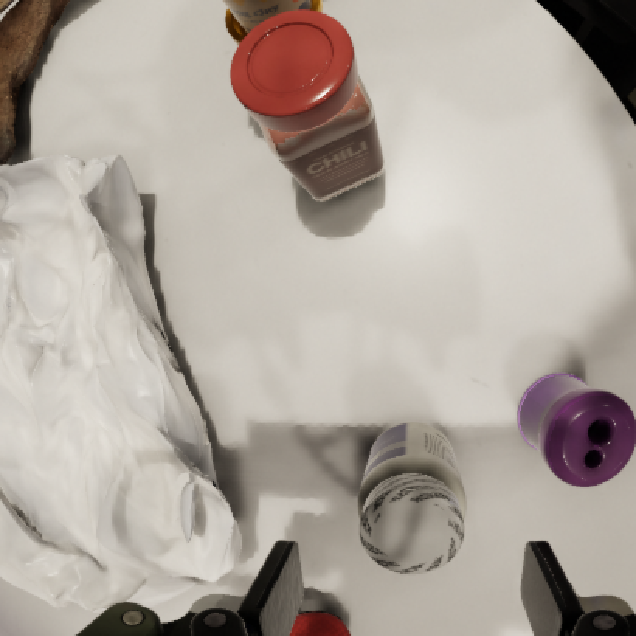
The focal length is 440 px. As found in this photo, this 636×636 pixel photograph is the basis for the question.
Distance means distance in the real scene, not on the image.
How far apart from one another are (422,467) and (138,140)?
257mm

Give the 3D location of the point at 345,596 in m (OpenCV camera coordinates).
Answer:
(0.008, 0.176, 0.245)

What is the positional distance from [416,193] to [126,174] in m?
0.16

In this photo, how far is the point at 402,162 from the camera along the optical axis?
229 mm

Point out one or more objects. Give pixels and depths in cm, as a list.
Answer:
- white plastic bag [22,312]: 28.4 cm

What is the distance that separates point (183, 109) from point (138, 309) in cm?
13.0

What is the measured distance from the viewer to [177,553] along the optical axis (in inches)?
8.53

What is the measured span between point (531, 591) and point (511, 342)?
147mm

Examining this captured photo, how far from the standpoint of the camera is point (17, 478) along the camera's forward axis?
11.40 inches

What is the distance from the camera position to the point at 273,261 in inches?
9.66

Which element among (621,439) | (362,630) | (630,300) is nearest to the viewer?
(621,439)

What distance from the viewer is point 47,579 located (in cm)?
25.6

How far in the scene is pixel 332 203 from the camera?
23.7 centimetres

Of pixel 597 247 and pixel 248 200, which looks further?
pixel 248 200

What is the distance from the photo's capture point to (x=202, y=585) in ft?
0.87

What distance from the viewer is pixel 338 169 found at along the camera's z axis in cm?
19.6

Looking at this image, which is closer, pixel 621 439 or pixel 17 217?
pixel 621 439

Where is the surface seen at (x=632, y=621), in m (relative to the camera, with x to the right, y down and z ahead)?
(0.063, 0.070, 0.064)
